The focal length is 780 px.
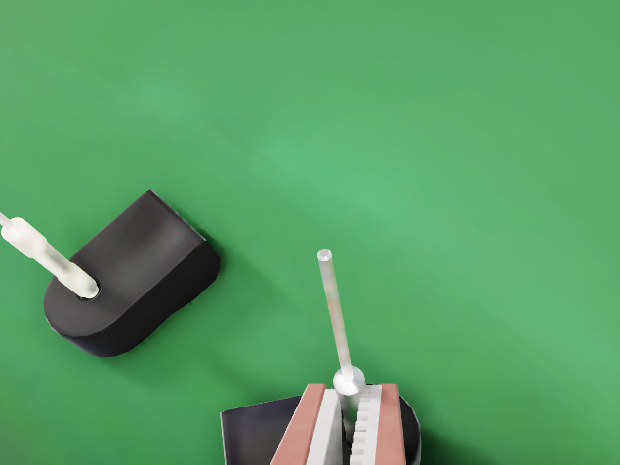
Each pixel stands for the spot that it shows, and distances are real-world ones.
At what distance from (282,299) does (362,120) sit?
0.222 ft

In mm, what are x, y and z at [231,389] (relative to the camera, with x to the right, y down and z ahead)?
(-21, 43, 217)

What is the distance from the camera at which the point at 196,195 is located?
0.253 m

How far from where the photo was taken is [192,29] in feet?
0.962

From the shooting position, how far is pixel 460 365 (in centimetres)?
20.7

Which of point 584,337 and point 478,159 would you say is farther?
point 478,159

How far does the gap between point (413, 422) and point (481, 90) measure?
12.2 cm

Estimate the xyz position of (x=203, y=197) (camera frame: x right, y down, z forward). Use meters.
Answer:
(-0.032, -0.011, 0.253)

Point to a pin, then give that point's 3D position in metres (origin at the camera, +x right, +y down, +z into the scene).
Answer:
[355, 379], at (0.009, 0.028, 0.148)

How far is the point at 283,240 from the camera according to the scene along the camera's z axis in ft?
0.783

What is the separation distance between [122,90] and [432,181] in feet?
0.378

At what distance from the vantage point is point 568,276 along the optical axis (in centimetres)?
21.4

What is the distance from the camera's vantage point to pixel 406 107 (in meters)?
0.256

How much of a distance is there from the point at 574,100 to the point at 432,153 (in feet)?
0.163

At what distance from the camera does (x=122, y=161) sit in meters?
0.267

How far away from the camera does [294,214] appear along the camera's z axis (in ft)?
0.796
